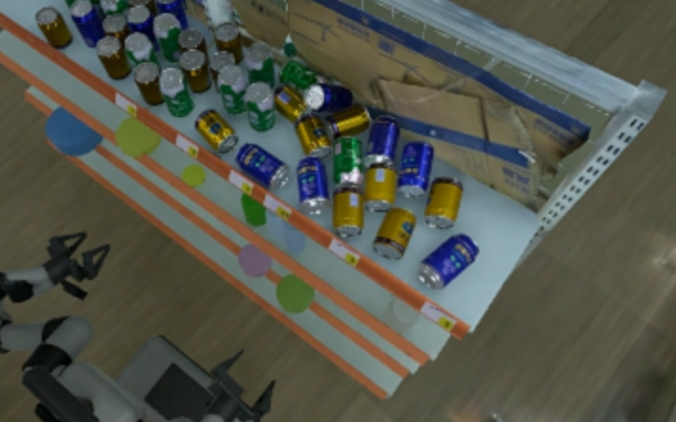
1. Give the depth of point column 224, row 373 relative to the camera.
1.00 m
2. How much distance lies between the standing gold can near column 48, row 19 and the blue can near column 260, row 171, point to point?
0.69 m
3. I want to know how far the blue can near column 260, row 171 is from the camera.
1.09 m
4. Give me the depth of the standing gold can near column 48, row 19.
1.21 m
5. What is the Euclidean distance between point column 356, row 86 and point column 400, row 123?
0.13 m
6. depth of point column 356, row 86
1.16 m
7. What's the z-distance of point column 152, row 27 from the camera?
1.21 m
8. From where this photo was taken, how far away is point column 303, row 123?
1.14 m
